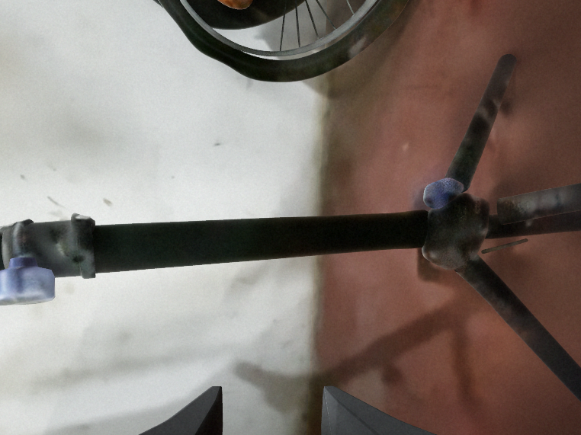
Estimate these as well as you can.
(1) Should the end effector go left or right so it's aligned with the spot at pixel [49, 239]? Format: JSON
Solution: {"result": "left"}
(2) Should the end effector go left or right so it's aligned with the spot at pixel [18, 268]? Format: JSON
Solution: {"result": "left"}
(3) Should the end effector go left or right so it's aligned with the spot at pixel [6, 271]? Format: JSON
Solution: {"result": "left"}
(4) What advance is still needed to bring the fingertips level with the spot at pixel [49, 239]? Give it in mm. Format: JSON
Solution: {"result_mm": 259}
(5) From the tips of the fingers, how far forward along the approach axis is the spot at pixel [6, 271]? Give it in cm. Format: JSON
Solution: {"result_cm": 21.4}
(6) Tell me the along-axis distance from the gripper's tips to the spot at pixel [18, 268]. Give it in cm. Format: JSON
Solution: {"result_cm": 21.5}
